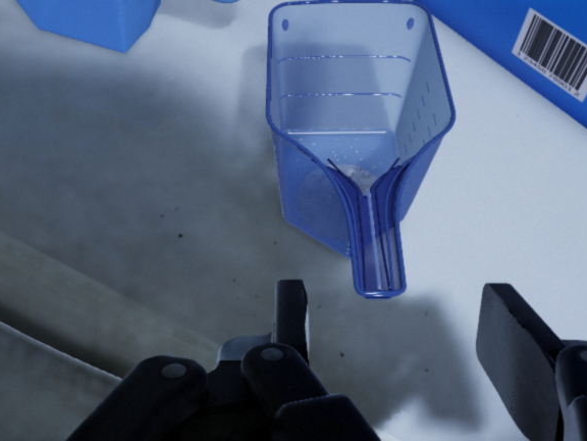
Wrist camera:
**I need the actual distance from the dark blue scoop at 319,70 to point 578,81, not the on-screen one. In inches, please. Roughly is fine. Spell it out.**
five inches

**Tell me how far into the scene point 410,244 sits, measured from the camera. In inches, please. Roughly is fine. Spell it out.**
eleven inches

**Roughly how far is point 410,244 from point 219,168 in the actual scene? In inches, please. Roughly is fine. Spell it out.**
four inches

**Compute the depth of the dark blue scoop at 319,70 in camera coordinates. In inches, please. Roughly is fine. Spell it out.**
eleven inches

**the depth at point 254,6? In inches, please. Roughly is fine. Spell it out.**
fourteen inches

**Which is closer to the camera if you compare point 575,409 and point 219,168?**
point 575,409

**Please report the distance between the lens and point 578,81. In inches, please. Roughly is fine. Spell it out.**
twelve inches

